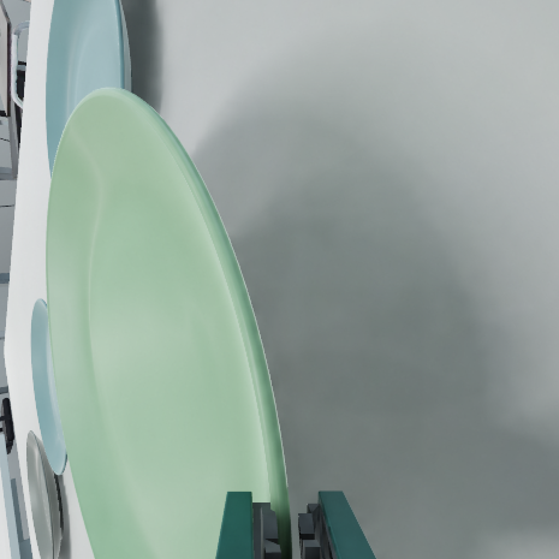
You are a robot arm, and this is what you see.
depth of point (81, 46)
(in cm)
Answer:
28.3 centimetres
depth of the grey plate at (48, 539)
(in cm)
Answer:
52.9 centimetres
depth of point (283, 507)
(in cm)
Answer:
6.0 centimetres
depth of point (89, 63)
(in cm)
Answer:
27.0 centimetres
